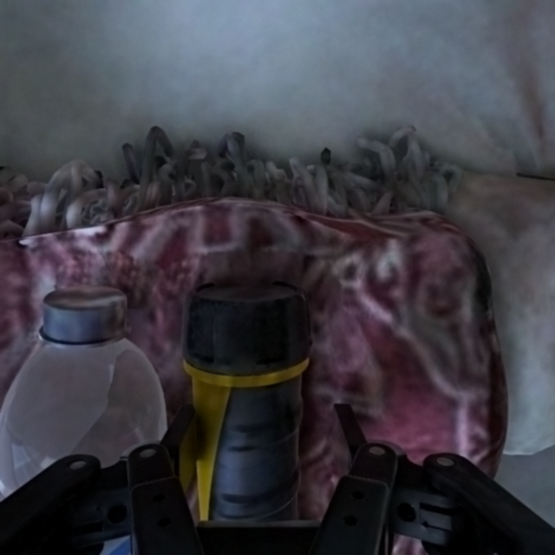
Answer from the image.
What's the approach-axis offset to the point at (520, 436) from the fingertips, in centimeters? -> ~4.0cm
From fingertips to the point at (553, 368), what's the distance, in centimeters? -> ~15.4cm
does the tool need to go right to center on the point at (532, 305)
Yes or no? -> yes
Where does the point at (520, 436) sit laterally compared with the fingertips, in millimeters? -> right: 133mm
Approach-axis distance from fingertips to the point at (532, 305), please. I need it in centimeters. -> ~3.1cm
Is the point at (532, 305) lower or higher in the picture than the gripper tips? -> higher
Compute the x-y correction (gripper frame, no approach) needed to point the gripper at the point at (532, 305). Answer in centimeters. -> right: 13.0cm and up: 4.6cm
